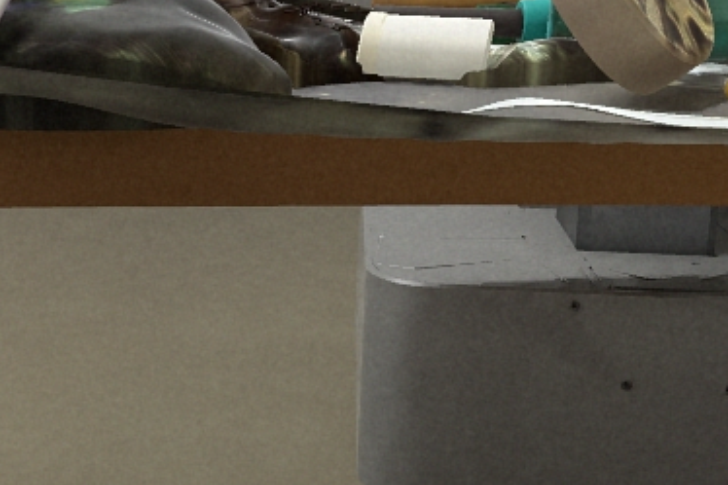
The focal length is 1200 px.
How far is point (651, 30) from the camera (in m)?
0.483
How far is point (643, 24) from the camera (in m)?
0.481
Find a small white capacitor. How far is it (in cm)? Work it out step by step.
Position in the image: (464, 47)
Edge pixels: (360, 42), (488, 51)
Span in the image = sqrt((488 - 360)**2 + (51 - 42)**2) = 128 px
Actual span ~ 5.6 cm
Distance from the camera = focal length * actual span / span in the image = 1200 * 5.6 / 128 = 52.5 cm
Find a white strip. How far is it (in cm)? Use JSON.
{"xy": [682, 121], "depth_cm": 43.0}
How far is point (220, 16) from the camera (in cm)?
48.9
